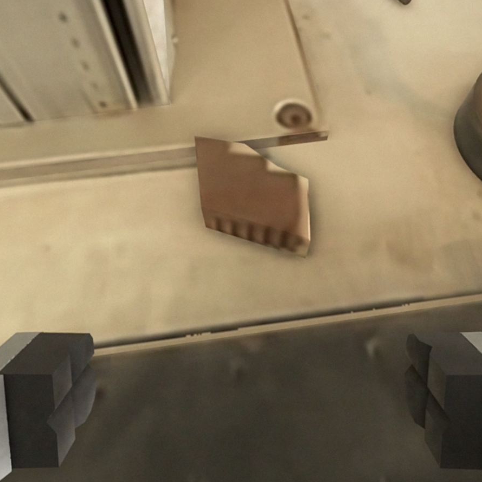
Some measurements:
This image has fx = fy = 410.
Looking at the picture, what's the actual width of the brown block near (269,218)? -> 41 millimetres
